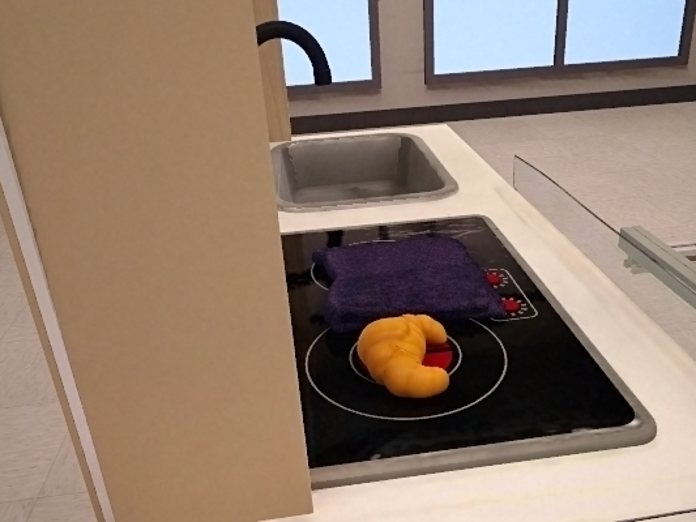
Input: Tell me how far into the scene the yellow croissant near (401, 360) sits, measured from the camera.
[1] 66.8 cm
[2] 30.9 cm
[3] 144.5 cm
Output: 2
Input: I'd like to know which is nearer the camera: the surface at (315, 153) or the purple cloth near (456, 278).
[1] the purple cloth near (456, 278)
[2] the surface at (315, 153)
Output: 1
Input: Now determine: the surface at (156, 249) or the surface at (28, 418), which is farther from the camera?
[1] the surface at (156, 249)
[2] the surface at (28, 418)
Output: 2
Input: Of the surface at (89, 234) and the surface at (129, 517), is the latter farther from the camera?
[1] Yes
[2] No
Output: 1
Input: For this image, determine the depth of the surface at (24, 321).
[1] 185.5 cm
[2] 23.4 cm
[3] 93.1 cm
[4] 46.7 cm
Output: 1
